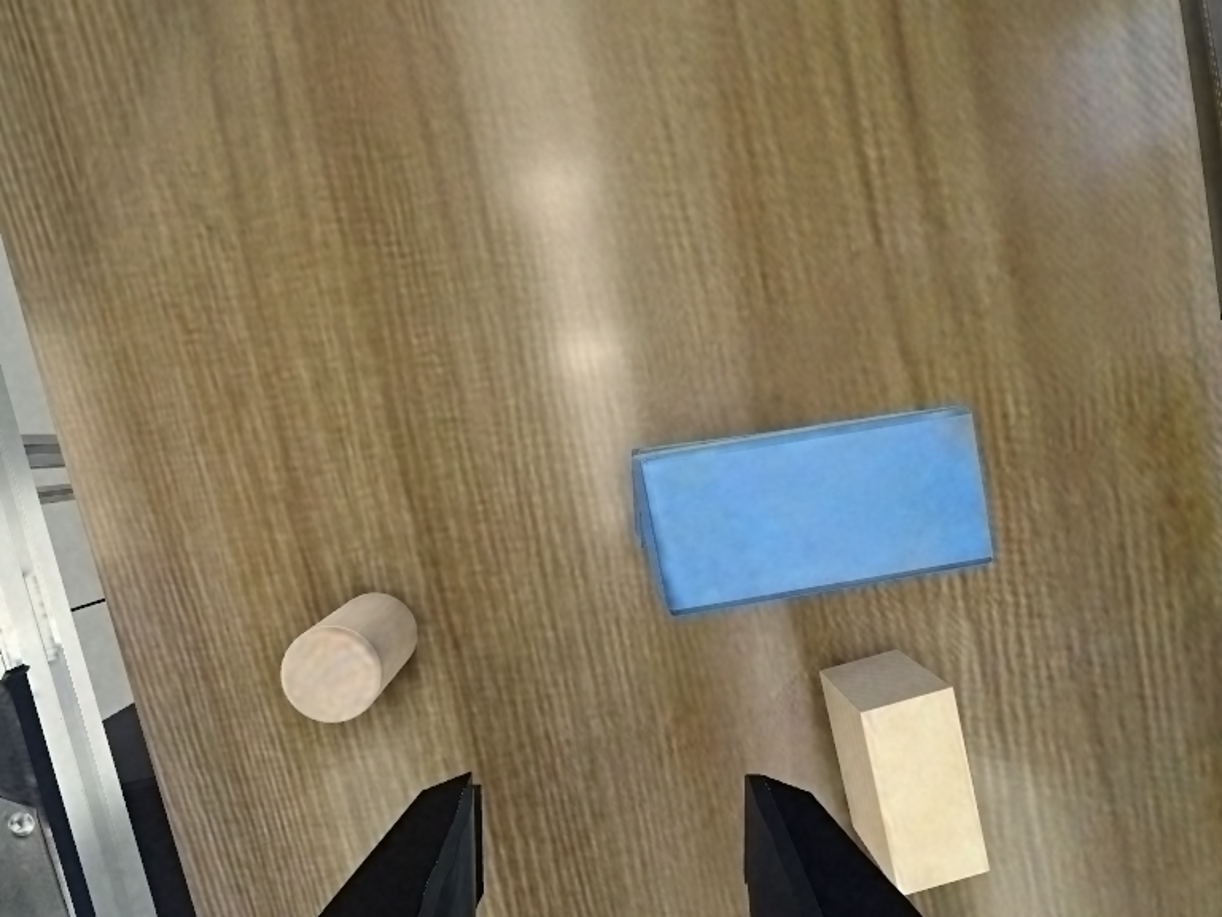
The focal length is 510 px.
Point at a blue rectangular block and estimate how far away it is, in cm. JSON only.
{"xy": [762, 510], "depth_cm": 8.8}
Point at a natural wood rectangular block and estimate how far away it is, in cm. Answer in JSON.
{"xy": [915, 842], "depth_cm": 15.7}
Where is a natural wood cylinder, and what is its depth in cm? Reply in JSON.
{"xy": [354, 639], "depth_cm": 14.6}
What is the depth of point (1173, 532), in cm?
18.5
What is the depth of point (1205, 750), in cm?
19.0
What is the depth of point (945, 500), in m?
0.09
